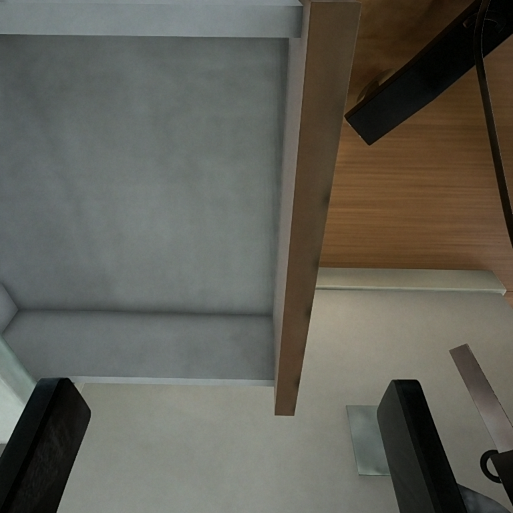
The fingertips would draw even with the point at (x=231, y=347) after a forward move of 5 inches.
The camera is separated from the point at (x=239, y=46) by 8 inches.
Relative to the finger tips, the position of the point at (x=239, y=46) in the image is higher.
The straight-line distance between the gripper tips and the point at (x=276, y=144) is 7 inches.
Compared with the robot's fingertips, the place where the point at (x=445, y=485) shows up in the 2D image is lower.
